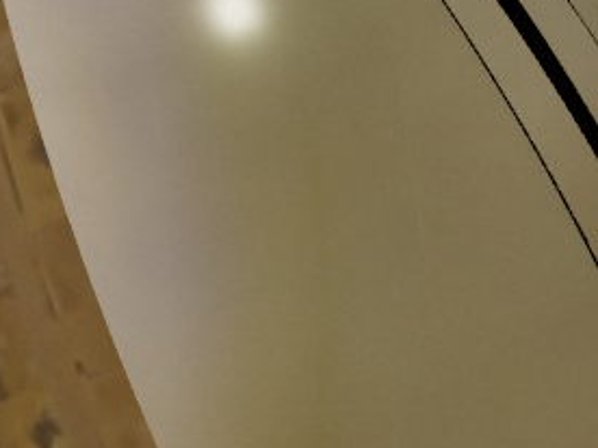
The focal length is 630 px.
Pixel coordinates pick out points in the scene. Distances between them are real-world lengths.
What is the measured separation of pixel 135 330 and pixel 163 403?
0.09 metres

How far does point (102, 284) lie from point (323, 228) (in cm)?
27.0

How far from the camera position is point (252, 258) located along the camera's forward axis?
2.311ft

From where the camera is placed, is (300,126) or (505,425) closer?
(505,425)

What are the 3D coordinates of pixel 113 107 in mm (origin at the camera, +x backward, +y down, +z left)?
(-755, -145, 233)

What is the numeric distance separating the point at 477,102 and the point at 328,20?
0.678 ft

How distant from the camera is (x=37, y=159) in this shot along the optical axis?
1898 millimetres

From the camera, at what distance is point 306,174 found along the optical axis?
710 mm

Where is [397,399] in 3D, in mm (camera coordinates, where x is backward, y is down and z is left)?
(-661, 191, -108)

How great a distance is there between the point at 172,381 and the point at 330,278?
8.49 inches

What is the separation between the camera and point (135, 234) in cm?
72.6

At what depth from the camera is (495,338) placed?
2.153 ft

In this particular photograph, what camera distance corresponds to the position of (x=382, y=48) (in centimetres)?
72.0

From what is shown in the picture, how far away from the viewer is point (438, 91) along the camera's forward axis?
704 mm

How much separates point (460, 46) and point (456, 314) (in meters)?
0.31

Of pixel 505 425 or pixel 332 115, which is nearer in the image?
pixel 505 425

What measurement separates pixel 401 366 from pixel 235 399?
186 millimetres

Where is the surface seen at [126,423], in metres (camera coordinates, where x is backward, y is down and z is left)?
(-1.736, 0.595, 0.492)

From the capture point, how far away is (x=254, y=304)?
2.285 feet

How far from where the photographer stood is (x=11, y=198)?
6.203ft
